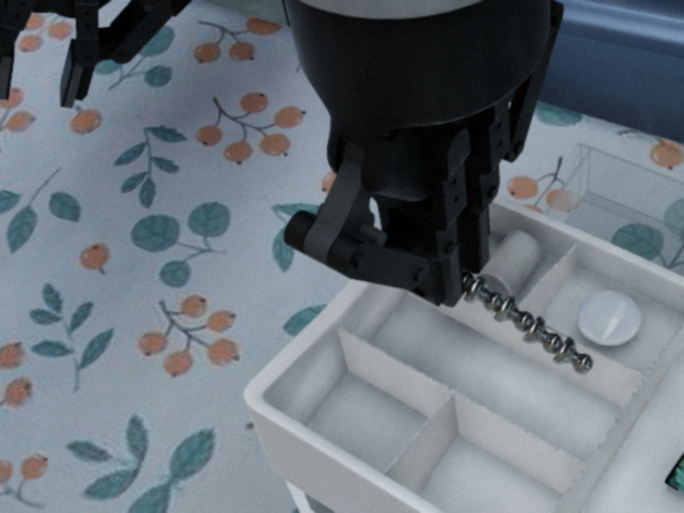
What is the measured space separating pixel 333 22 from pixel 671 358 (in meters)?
0.252

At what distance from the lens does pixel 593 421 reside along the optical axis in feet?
1.570

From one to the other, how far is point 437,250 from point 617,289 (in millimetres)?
151

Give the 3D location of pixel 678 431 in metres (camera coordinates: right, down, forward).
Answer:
(0.137, 0.071, 0.471)

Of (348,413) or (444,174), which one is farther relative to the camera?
(348,413)

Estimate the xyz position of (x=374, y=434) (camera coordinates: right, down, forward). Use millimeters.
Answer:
(14, 76, 489)

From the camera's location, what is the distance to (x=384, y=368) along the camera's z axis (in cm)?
48.0

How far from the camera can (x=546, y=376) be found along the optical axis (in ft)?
1.617

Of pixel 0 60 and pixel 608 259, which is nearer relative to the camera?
pixel 608 259

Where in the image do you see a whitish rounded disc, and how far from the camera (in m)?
(602, 323), 0.492 m

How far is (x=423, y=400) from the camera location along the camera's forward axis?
0.479 metres

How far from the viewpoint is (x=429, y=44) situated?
294mm

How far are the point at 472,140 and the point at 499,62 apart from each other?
0.073 metres

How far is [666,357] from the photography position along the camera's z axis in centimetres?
46.8

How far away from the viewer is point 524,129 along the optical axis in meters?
0.411

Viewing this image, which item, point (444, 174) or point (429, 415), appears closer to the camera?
point (444, 174)

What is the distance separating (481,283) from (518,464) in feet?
0.271

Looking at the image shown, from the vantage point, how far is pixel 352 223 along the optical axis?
34.7 centimetres
